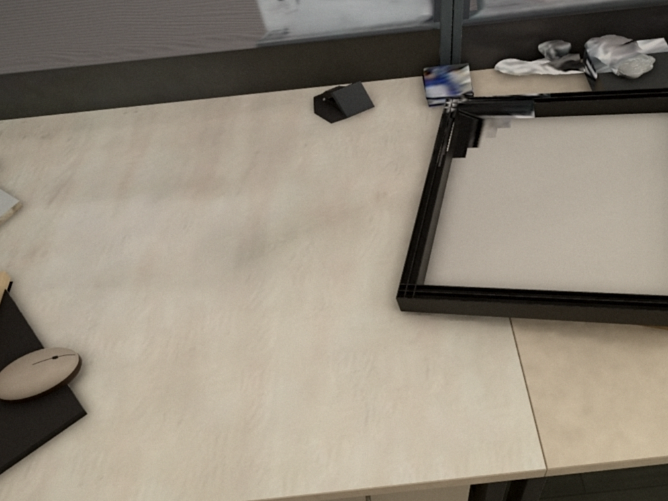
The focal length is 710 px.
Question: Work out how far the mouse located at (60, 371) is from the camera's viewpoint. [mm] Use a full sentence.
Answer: From the viewpoint of this photo, the mouse located at (60, 371) is 963 mm away.

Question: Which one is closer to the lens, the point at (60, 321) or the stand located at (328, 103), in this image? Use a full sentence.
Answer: In this photo, of the point at (60, 321) and the stand located at (328, 103), the one closer to the camera is the point at (60, 321).

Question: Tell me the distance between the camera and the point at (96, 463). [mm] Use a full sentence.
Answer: The range from the camera to the point at (96, 463) is 917 mm.

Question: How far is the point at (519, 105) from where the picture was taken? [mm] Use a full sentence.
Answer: The point at (519, 105) sits 1159 mm from the camera.

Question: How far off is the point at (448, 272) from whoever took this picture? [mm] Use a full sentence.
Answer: The distance from the camera to the point at (448, 272) is 1020 mm.

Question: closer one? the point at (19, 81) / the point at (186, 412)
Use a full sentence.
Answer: Measured from the camera, the closer of the point at (19, 81) and the point at (186, 412) is the point at (186, 412).

